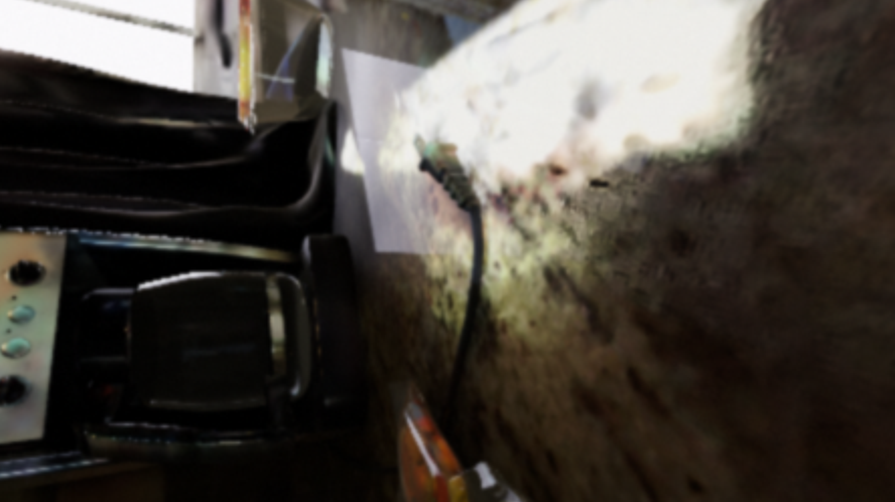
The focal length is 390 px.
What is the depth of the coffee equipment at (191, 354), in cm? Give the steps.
Actual span ~ 15.9 cm
Opposite edges: (191, 274), (191, 463)
Span in pixels = 463 - 274 = 189 px
Depth = focal length * actual span / span in pixels = 390 * 15.9 / 189 = 32.8 cm
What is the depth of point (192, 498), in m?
0.468
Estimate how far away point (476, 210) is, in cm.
17.7
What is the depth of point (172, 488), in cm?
46.5
